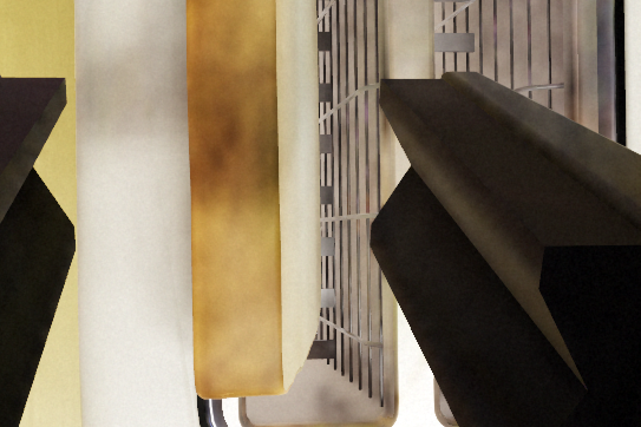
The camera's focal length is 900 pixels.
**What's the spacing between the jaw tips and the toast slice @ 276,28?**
0.041 metres

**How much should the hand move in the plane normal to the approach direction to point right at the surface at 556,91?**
right by 0.078 metres, then down by 0.011 metres

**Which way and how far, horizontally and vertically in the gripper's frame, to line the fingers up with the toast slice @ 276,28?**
right by 0.010 metres, then up by 0.011 metres

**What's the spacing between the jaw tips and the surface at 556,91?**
0.119 metres

